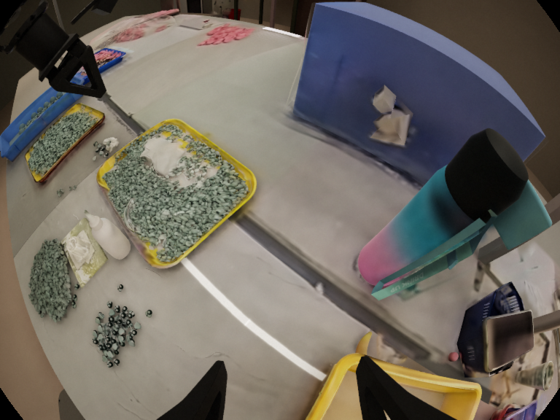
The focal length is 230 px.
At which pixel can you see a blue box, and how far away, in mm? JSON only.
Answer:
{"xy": [413, 75], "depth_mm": 263}

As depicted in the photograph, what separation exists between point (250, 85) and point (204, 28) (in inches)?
27.42

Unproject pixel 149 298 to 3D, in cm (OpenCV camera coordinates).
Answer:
(-17.4, 11.8, 25.4)

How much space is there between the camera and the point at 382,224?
344 mm

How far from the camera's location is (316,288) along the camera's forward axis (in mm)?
285

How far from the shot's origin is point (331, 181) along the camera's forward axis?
37.7 cm

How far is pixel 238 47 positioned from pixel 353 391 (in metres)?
0.958

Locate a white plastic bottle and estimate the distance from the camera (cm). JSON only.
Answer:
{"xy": [112, 240], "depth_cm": 24.2}

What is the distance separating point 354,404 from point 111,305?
34.8 cm

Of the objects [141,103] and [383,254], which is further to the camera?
[141,103]

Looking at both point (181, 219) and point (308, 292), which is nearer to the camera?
point (308, 292)

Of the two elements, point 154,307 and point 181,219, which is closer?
point 154,307

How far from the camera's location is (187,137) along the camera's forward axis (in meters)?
0.397

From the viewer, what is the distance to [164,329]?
237mm

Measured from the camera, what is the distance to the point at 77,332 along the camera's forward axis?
0.206 m

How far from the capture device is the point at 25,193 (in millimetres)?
304

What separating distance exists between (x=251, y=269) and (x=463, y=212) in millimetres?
248

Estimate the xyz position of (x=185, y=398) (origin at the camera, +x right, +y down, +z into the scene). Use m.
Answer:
(-0.034, 0.068, 0.057)

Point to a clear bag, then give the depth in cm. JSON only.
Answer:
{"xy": [144, 24], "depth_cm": 84.1}

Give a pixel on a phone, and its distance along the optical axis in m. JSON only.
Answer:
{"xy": [499, 345], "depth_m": 0.169}

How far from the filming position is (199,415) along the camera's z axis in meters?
0.052
